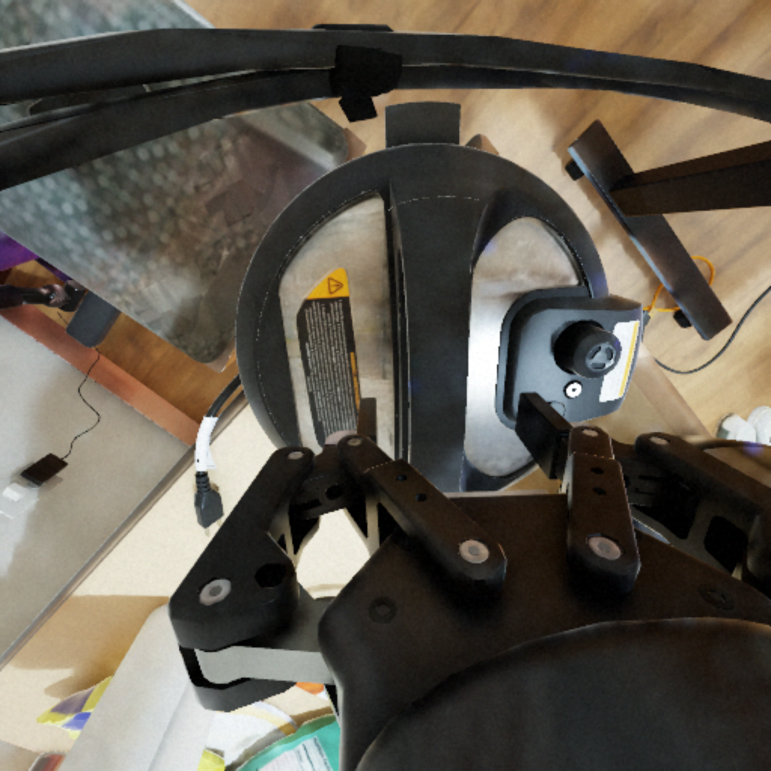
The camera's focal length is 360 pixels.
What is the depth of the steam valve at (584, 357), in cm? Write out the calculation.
True size ≈ 2.7 cm
Edge pixels: (576, 373), (599, 328)
Apparent size = √((599 − 576)² + (373 − 328)²) = 51 px
Distance = focal length × true size / apparent size = 360 × 2.7 / 51 = 19.1 cm
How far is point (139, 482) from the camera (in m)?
0.887
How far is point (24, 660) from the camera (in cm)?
41.3
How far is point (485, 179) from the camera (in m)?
0.193
